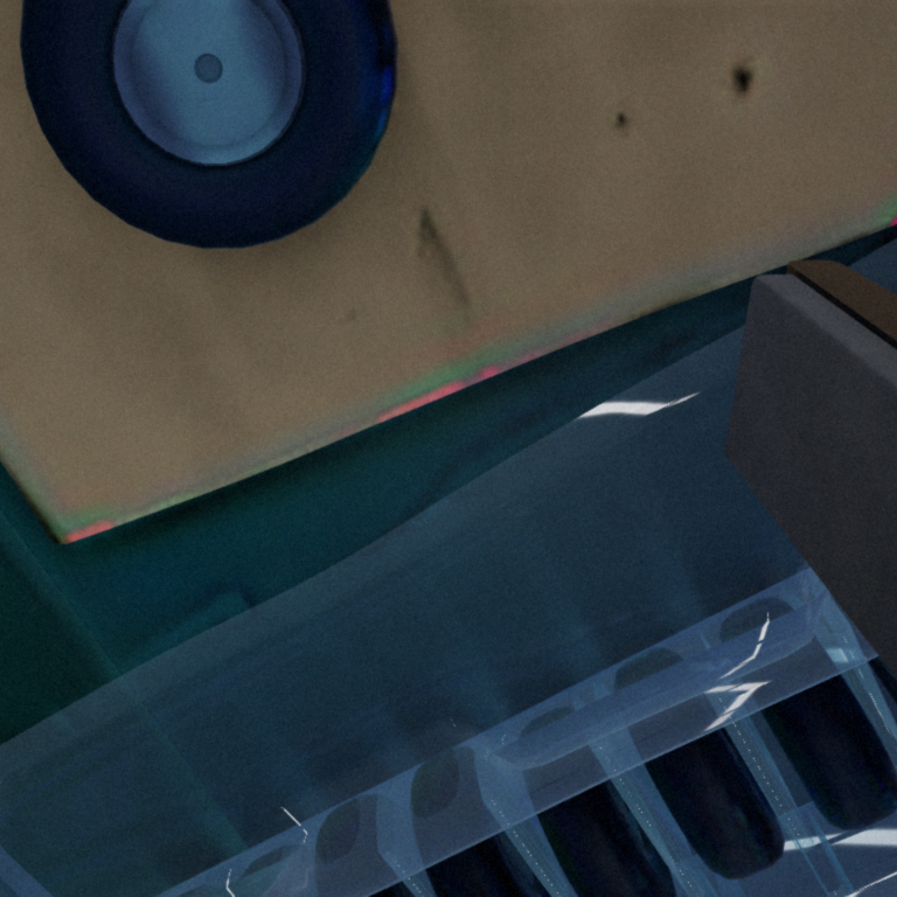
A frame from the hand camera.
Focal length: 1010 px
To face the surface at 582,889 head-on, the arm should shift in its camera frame down.
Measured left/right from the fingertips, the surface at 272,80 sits 0.3 inches left.
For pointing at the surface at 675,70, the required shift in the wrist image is up.
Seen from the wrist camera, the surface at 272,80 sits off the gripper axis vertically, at 0.8 inches up.
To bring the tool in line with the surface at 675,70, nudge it right.
